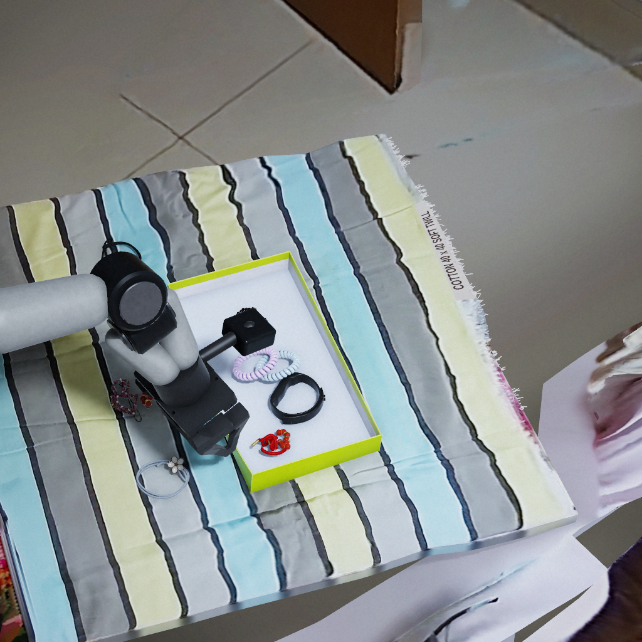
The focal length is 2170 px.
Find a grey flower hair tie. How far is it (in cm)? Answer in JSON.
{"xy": [175, 466], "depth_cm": 234.8}
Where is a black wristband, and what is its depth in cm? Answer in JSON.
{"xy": [296, 419], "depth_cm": 238.4}
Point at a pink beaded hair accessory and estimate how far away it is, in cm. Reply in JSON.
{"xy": [112, 397], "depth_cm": 241.4}
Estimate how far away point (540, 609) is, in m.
2.29
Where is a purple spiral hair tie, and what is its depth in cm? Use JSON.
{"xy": [235, 366], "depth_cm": 243.0}
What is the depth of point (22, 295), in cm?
205.8
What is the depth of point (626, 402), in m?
2.46
